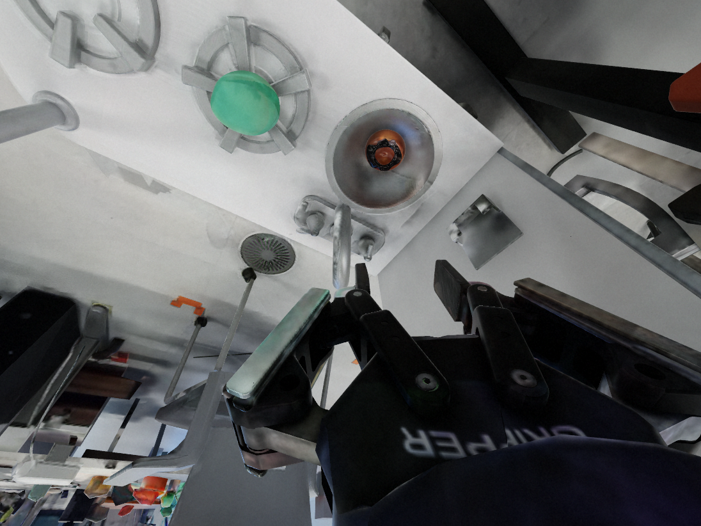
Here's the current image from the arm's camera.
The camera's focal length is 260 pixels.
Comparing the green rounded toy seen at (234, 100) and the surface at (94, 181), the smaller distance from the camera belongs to the green rounded toy seen at (234, 100).
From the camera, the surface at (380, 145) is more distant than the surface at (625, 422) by 0.295 m.
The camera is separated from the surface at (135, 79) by 0.277 m.
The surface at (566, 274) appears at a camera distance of 0.232 m.
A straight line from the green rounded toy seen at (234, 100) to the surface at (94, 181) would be 0.922 m long.
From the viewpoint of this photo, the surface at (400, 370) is 0.075 m away.
